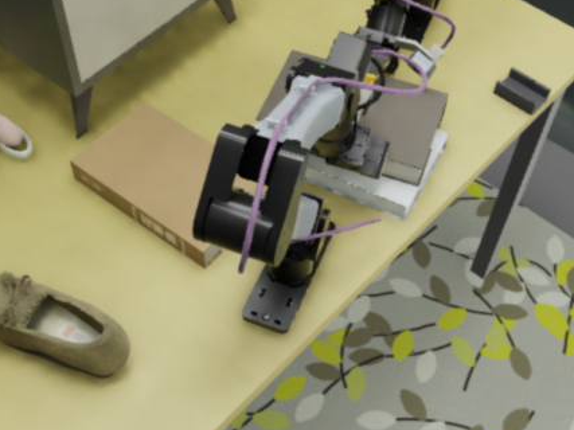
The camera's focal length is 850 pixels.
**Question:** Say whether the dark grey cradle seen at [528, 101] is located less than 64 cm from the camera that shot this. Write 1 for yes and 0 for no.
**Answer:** 0

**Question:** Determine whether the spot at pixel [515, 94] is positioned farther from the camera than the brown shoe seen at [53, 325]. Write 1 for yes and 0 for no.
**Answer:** 1

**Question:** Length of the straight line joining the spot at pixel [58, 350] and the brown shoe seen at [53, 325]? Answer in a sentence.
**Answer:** Measured in 3D, the distance from the spot at pixel [58, 350] to the brown shoe seen at [53, 325] is 7 cm.

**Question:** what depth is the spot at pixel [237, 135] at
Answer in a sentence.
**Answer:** The camera is separated from the spot at pixel [237, 135] by 85 cm.

